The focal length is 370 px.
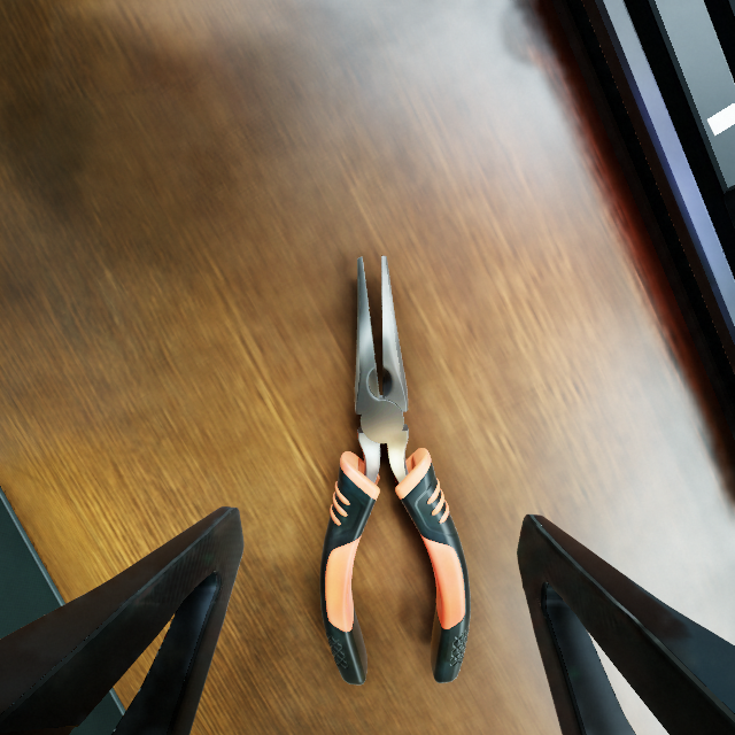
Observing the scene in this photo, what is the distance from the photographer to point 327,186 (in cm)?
13.8

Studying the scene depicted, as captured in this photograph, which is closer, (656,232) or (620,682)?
(656,232)

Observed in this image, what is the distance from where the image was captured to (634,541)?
15.0cm

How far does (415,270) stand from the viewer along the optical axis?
0.462 ft

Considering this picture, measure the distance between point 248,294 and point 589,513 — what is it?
0.161m

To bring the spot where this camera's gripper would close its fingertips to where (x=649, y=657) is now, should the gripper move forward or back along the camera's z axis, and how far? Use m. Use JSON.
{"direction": "back", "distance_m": 0.046}

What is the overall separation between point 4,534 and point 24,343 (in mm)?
79

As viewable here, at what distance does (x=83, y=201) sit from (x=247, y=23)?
0.090 metres

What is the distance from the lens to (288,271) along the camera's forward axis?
143mm

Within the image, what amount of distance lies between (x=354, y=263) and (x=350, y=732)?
205 mm

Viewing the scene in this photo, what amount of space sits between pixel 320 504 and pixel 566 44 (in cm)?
19.2

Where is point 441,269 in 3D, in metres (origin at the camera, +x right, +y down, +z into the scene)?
(0.028, -0.037, 0.140)

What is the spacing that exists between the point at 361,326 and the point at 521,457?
8.3 cm

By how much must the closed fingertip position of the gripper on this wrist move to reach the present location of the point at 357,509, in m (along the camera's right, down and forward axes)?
(-0.006, 0.009, 0.040)

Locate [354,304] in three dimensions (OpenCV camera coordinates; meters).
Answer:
(-0.005, -0.024, 0.143)

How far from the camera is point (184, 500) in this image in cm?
15.7

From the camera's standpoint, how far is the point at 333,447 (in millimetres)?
151

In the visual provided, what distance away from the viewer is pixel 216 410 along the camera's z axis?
15.1 cm

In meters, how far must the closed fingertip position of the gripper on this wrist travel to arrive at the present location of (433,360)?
0.071

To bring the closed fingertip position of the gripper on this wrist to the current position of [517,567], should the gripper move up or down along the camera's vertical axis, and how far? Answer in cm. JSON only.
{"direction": "down", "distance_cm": 4.0}

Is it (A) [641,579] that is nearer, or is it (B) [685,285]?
(B) [685,285]

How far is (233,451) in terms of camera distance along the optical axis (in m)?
0.153

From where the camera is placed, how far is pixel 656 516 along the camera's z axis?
0.148 metres

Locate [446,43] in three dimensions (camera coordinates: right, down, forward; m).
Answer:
(0.028, -0.114, 0.131)
